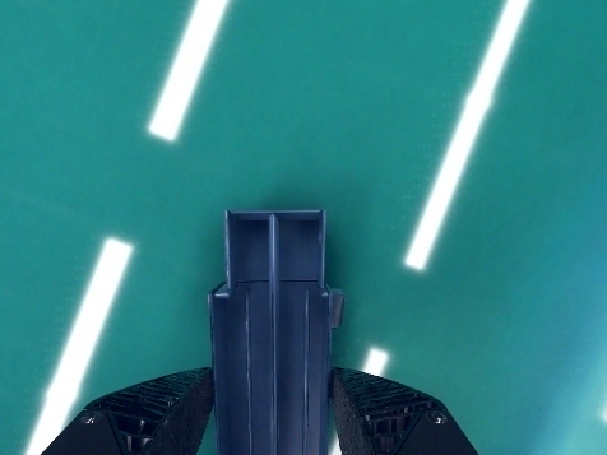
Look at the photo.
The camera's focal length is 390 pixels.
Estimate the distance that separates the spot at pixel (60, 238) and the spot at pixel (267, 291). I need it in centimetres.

about 10.2 cm

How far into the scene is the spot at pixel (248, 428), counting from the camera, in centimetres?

about 17.2 cm

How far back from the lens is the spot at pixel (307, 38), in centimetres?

about 17.7 cm

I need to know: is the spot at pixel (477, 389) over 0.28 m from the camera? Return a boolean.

false

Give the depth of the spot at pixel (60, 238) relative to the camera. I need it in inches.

about 7.0 in

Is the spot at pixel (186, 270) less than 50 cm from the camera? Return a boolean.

true

